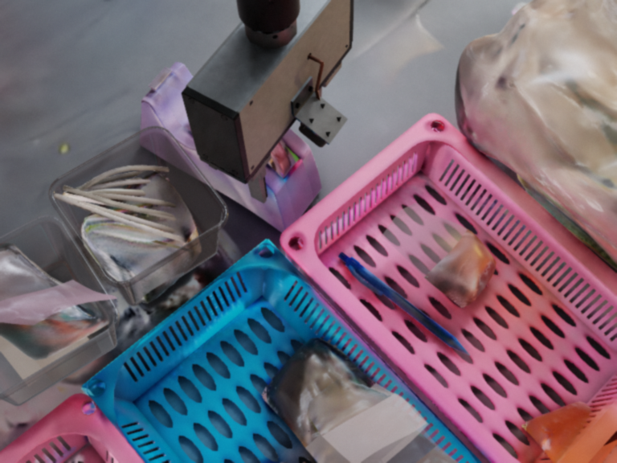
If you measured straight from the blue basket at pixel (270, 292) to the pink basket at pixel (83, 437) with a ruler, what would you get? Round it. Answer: 20 cm
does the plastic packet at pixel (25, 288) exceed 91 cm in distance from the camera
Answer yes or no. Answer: no
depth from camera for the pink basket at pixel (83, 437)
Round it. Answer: 67 cm
